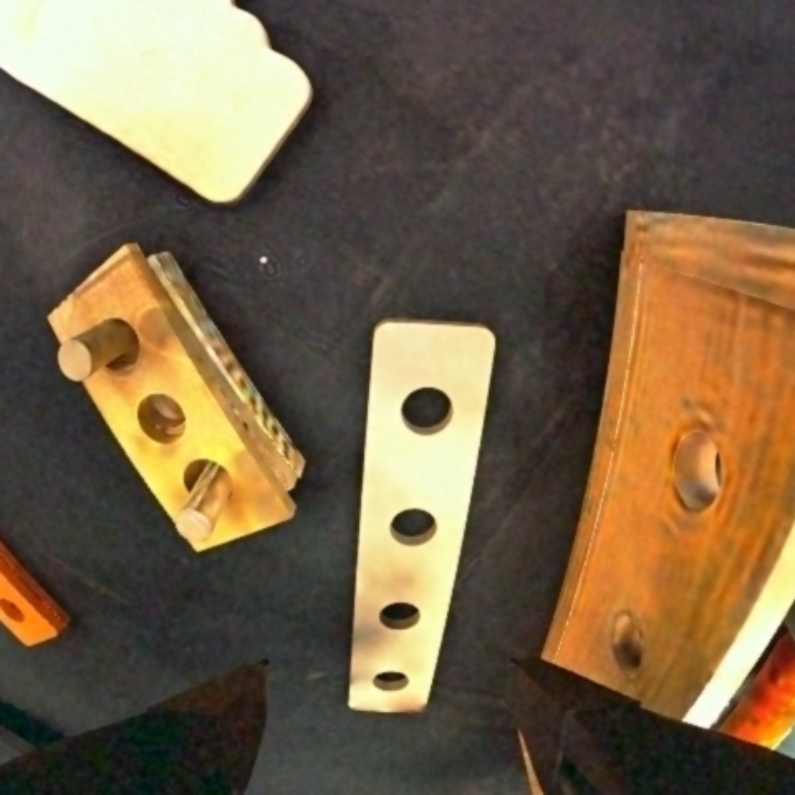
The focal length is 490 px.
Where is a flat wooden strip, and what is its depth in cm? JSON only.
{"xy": [406, 464], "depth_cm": 12.6}
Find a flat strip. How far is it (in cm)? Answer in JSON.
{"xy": [30, 625], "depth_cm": 14.6}
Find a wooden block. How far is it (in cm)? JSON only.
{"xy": [159, 466], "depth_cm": 10.8}
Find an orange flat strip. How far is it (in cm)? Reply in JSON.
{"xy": [55, 608], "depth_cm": 15.2}
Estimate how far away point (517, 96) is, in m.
0.099
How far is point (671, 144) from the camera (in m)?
0.102
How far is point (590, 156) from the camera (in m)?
0.104
